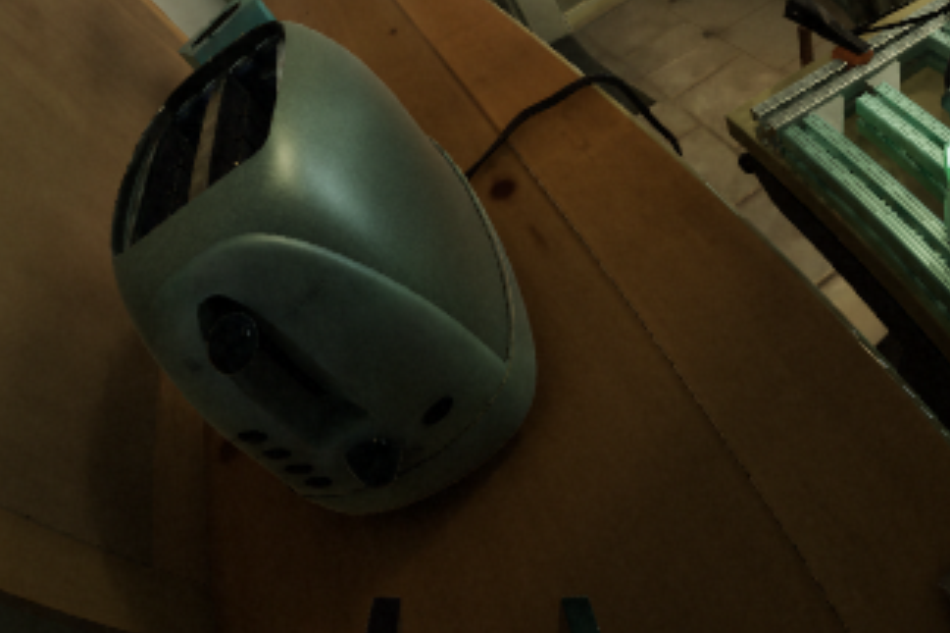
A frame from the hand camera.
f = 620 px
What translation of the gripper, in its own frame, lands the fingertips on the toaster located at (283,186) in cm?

It's 7.0 cm to the left, 11.4 cm up and 8.7 cm forward.

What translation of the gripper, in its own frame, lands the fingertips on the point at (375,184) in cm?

It's 4.1 cm to the left, 11.5 cm up and 11.8 cm forward.

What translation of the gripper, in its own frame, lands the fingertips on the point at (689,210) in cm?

It's 12.6 cm to the right, 10.4 cm up and 20.6 cm forward.

